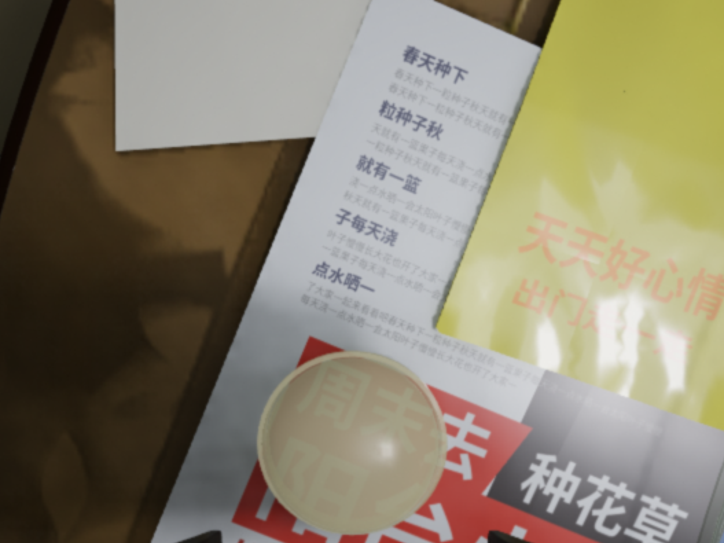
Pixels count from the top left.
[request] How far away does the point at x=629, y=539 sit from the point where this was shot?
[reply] Maybe 7.6 in.
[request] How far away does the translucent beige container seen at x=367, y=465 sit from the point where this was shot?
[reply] Maybe 6.6 in.
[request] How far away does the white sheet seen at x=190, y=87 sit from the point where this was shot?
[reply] Maybe 6.9 in.
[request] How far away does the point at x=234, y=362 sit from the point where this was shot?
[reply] Maybe 7.3 in.
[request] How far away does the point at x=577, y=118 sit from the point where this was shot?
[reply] Maybe 6.8 in.
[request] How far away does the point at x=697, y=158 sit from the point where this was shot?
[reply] Maybe 6.9 in.
